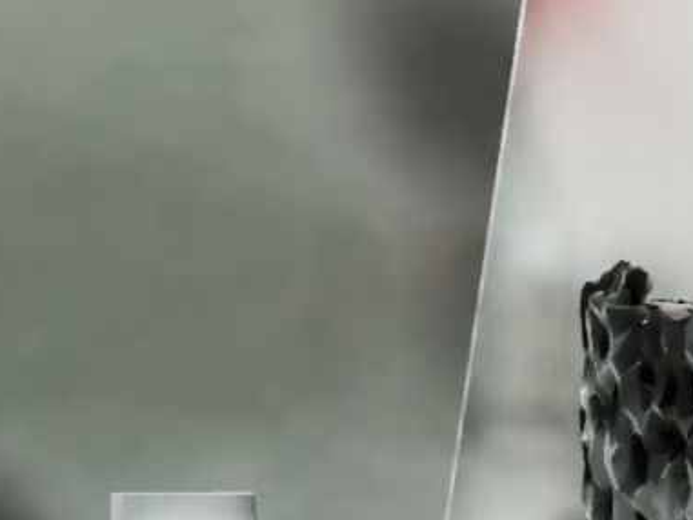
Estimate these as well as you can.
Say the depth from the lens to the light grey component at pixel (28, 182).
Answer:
9.2 centimetres
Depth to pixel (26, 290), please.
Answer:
9.4 centimetres
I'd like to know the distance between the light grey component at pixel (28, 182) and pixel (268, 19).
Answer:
2.1 centimetres
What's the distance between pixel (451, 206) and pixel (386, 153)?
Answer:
0.6 centimetres
